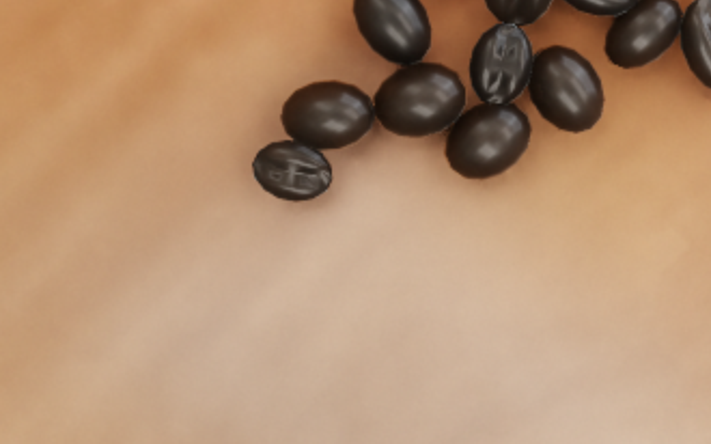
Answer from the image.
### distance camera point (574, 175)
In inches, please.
5.4 inches

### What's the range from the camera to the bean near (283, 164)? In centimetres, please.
13.6 centimetres

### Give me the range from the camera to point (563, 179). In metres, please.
0.138 metres

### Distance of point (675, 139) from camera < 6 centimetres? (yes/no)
no

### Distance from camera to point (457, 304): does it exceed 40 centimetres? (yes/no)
no

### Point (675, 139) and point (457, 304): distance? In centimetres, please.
3.0 centimetres

